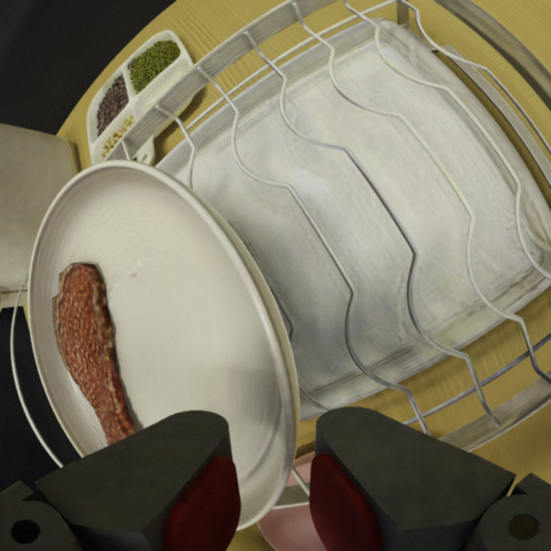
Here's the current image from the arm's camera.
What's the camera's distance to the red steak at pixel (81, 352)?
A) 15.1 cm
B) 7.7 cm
A)
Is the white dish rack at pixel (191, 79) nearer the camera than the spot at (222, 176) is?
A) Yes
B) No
A)
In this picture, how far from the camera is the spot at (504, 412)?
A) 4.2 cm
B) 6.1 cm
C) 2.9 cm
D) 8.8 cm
D)
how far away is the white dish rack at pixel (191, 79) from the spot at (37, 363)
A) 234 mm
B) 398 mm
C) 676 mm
A)
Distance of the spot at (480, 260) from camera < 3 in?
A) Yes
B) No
B)
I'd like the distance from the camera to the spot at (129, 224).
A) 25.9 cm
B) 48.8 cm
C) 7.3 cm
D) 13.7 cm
D)
